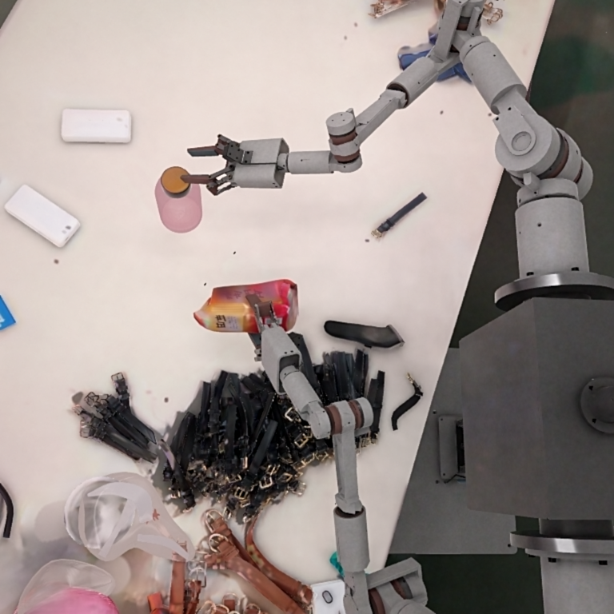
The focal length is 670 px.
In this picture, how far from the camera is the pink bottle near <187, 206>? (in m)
approx. 1.38 metres
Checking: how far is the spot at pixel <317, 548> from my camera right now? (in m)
approx. 1.38 metres
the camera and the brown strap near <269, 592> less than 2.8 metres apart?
yes
